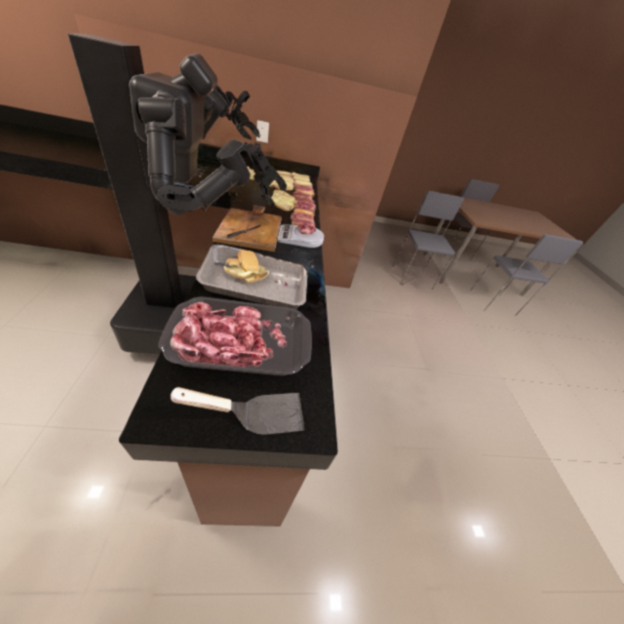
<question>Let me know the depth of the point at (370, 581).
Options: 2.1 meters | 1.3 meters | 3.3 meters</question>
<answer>1.3 meters</answer>
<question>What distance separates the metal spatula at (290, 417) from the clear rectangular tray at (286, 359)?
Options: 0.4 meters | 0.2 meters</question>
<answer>0.2 meters</answer>
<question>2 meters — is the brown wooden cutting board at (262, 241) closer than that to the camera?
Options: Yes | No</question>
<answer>Yes</answer>
